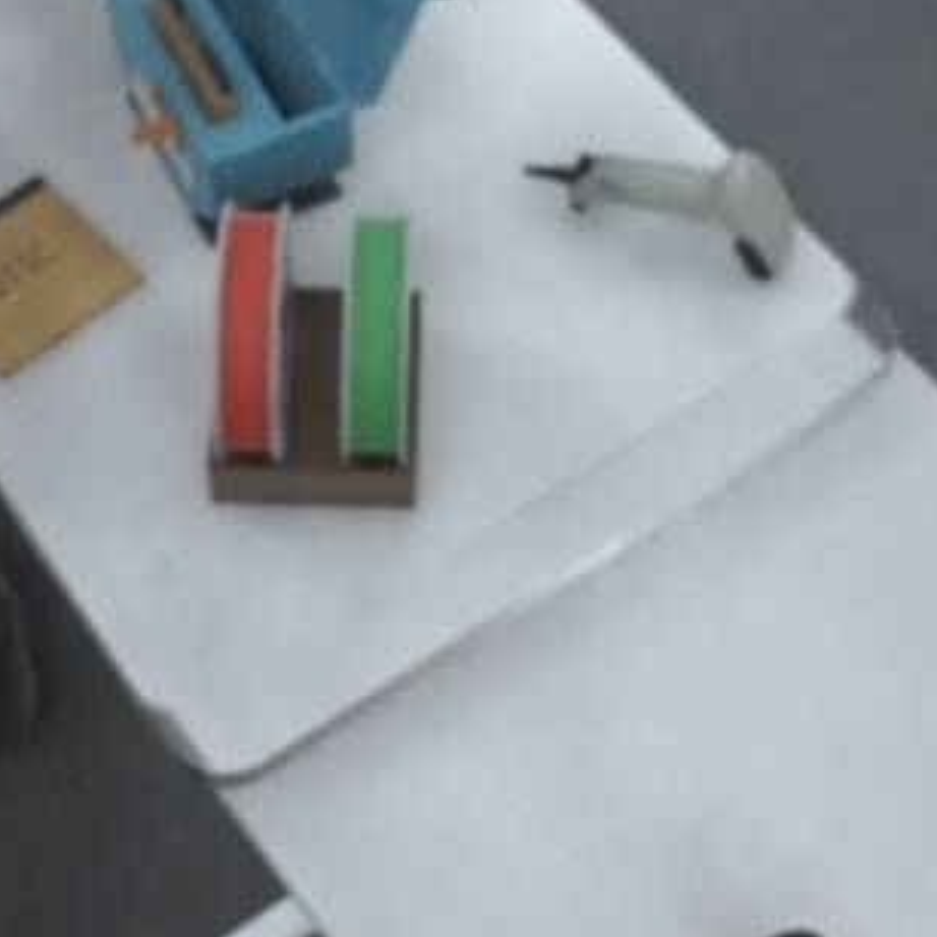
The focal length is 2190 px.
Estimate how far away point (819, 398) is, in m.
1.546
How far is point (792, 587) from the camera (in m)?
1.502
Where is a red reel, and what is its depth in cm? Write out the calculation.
Pixel: (245, 334)
Opposite edges: (247, 448), (257, 214)
Size in the image = √((257 - 247)² + (448 - 214)²) = 234 px
Real size ≈ 15.2 cm
Depth = focal length · real size / size in the image = 2190 · 15.2 / 234 = 142.3 cm
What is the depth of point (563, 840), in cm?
139.0
